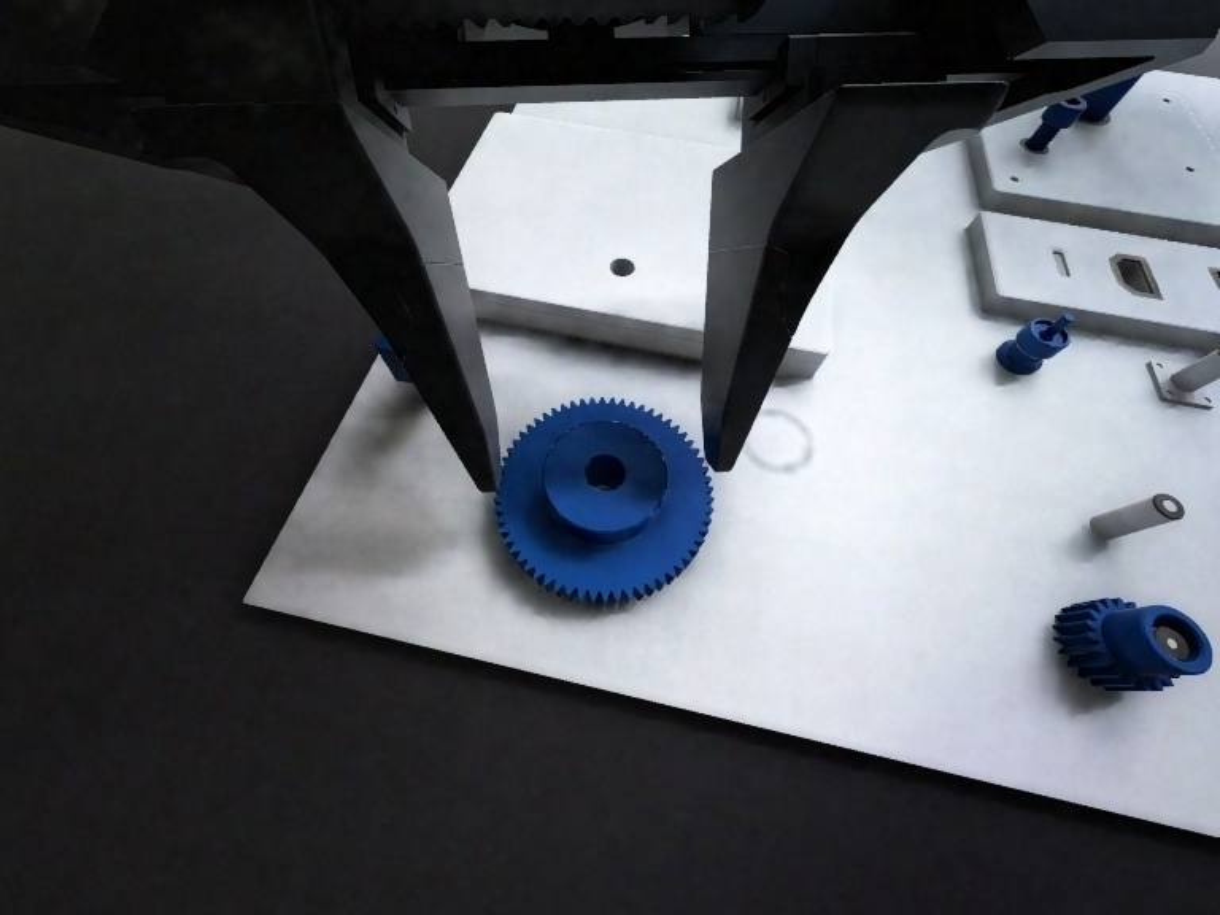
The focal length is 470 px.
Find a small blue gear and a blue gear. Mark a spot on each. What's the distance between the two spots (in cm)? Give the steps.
Small blue gear: pixel (1104, 628), depth ≈ 12.0 cm
Blue gear: pixel (571, 529), depth ≈ 12.3 cm
Difference across the image ≈ 13.9 cm
Depth difference = 12.3 - 12.0 = 0.3 cm
Straight-line distance = √(difference across the image² + depth difference²) = √(13.9² + 0.3²) = 13.9 cm
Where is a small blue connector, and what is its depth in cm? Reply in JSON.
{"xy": [1044, 331], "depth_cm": 16.0}
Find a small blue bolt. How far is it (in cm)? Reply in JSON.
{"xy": [1052, 118], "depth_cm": 20.6}
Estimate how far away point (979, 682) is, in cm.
12.4
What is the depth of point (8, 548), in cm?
13.8
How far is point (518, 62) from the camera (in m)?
0.081
